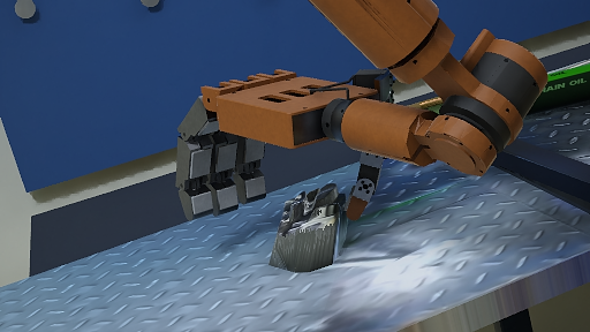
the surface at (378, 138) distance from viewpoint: 1.0 metres
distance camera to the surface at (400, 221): 1.3 metres
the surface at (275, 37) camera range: 1.8 metres
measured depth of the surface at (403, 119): 1.0 metres
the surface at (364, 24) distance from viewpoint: 0.9 metres
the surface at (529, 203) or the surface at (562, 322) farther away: the surface at (562, 322)
